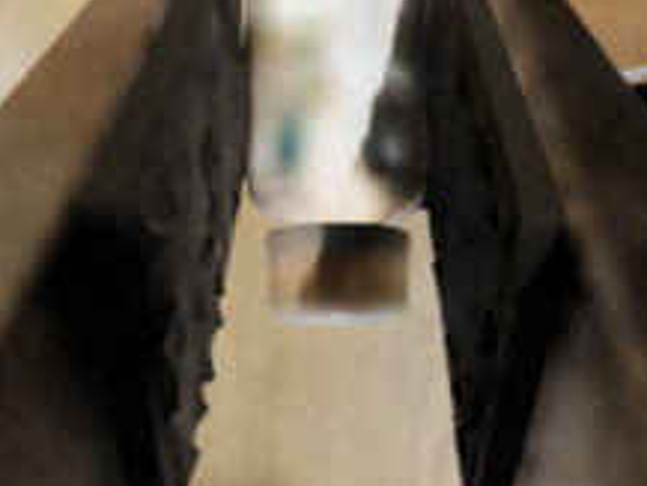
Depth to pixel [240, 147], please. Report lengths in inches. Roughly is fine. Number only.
3
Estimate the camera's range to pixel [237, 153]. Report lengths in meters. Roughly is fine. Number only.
0.07
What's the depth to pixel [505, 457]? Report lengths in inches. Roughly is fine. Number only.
2
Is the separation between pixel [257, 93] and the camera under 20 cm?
yes
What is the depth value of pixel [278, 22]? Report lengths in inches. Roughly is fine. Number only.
3
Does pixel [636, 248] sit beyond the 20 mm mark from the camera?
yes
